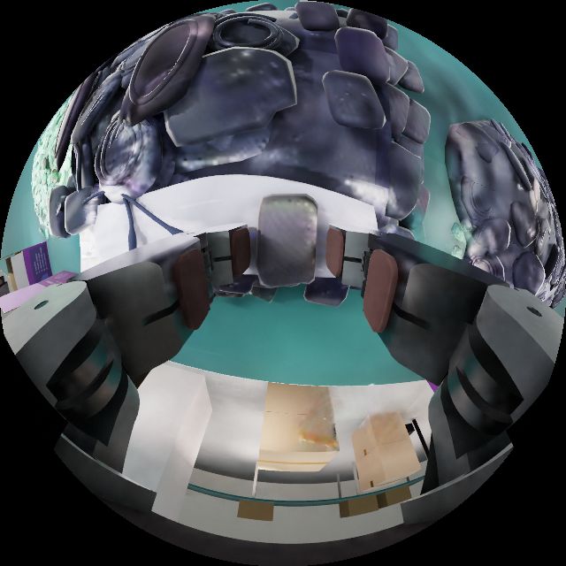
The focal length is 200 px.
Camera-to-rounded rectangular block located at (x=282, y=255) range? ~14.1 centimetres
how far apart the purple rounded slab located at (x=371, y=80) and the rounded rectangular block located at (x=282, y=255) ~19.8 centimetres
which one closer to camera, point (x=240, y=65) or point (x=317, y=127)? point (x=240, y=65)
i need the depth for point (x=241, y=209) ~15.1 centimetres
What depth does the camera see the dark blue cable located at (x=172, y=230) at? ~13.6 centimetres
The purple rounded slab located at (x=371, y=80) — depth? ~10.0 centimetres
